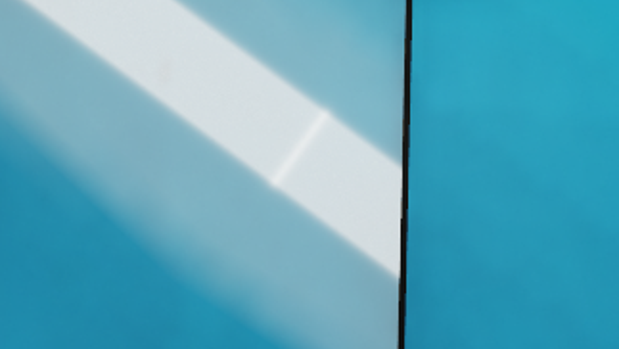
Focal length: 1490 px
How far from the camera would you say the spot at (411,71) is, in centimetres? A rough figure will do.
Approximately 24cm.
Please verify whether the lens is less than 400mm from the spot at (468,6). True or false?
True
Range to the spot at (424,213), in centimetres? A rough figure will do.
About 24cm from the camera.
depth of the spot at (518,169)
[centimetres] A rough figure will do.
It's roughly 25cm from the lens.
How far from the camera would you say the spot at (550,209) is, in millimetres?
About 245mm from the camera.
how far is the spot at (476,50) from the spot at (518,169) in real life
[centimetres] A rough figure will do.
Straight line: 2cm.
